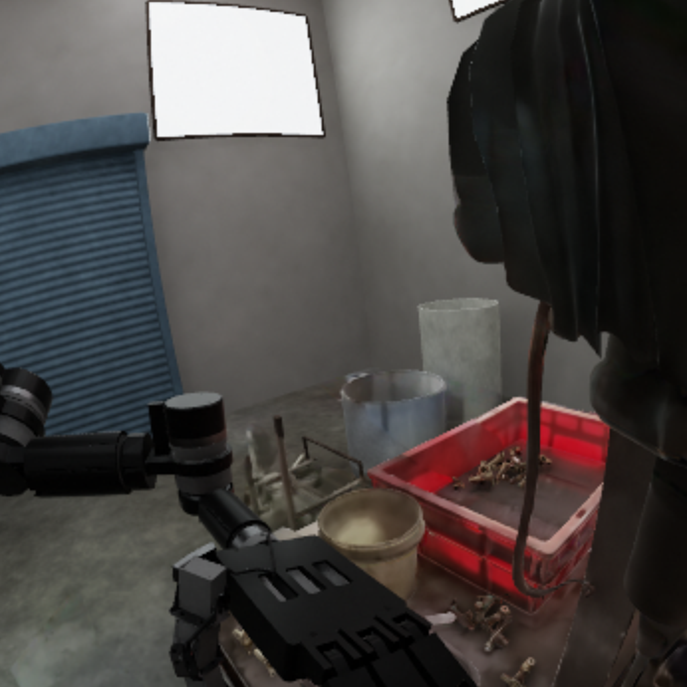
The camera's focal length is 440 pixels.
For this image, is the cable @ [541, 348] less than 13 centimeters away from the camera? Reply YES or NO. Answer: NO.
Let me know the depth of the point at [28, 616]. Answer in centimeters. Answer: 133.7 centimeters.
Give the depth of the point at [552, 566] relative to the camera. Answer in centimeters. Answer: 40.3 centimeters.
How far off is the point at [108, 606] from whoever took this picture? Answer in centimeters. Answer: 145.7 centimeters.
depth check: the point at [145, 660] beyond the point at [584, 451]? Reply YES or NO. Answer: YES.
